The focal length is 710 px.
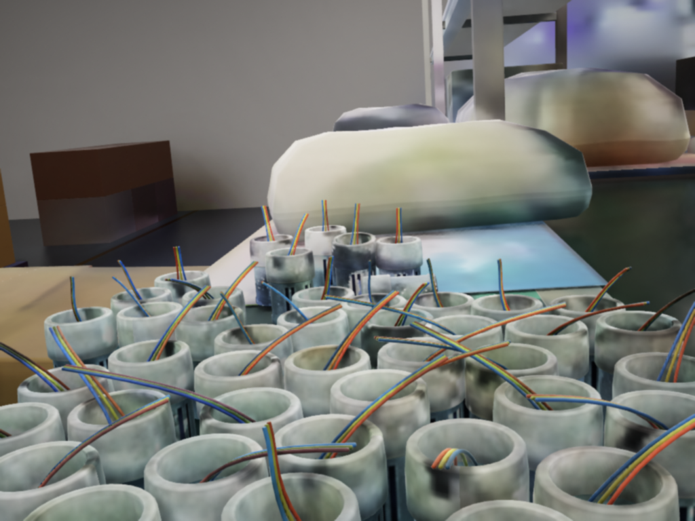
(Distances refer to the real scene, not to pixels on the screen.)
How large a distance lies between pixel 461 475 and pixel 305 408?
0.096 m

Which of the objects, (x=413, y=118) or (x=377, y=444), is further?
(x=413, y=118)

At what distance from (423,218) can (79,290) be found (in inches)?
31.29

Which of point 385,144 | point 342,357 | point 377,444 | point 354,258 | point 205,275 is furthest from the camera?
point 385,144

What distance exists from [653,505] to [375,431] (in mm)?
81

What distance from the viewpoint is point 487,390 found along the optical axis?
263 mm

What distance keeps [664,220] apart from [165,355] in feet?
2.489

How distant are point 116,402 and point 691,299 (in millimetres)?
452

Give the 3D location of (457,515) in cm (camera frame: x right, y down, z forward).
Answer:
(2.6, 6.2, 17.0)

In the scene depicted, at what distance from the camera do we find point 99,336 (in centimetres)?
36.9

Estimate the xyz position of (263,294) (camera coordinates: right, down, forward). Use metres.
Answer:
(-0.067, 0.027, 0.561)

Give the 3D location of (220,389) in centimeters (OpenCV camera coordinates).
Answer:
(-4.9, 4.9, 27.1)

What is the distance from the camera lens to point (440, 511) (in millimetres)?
195

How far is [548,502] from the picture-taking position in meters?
0.179

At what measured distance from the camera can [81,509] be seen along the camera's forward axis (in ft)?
0.634

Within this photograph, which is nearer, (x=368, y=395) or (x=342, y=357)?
(x=368, y=395)

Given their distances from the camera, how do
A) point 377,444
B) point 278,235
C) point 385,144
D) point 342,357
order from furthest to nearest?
point 385,144 → point 278,235 → point 342,357 → point 377,444

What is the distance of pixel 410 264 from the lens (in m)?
0.527

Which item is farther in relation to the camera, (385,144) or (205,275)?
(385,144)

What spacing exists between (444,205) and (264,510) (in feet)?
2.212

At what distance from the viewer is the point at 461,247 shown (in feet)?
2.472

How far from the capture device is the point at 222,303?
371mm

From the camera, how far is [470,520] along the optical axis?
17.2cm
